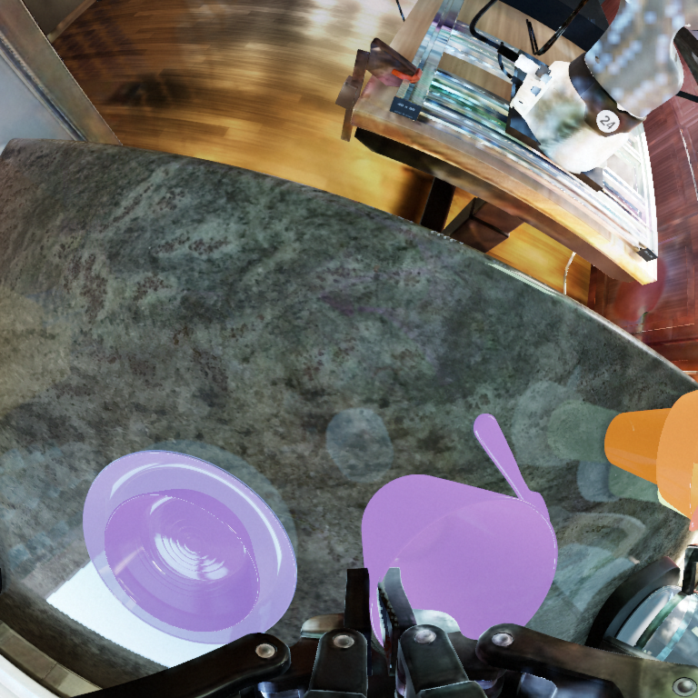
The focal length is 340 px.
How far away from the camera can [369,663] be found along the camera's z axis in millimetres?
67

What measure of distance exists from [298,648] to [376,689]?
0.329 metres

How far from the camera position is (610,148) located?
0.325 metres

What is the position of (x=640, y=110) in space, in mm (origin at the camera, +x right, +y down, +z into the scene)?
(346, -284, 230)

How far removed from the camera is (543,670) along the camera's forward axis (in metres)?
0.042

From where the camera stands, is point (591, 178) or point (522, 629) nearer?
point (522, 629)

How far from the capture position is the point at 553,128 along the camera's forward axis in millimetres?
339

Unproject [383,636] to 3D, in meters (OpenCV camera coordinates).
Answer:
(0.011, 0.089, 0.080)

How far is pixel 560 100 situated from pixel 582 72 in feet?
0.184

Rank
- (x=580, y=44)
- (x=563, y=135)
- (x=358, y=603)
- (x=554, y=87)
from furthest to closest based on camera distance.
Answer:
(x=580, y=44)
(x=563, y=135)
(x=554, y=87)
(x=358, y=603)

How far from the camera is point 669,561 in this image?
0.278 meters

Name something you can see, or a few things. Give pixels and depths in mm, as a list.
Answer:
- purple plastic utensil [503, 456]: 261 mm
- purple bowl [205, 562]: 225 mm

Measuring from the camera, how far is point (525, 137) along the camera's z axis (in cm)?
37.2

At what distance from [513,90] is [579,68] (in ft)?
0.497

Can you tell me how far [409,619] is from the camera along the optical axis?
0.239 feet

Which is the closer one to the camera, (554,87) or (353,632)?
(353,632)

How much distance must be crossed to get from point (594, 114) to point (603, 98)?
2.8cm

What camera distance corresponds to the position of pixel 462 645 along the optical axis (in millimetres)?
61
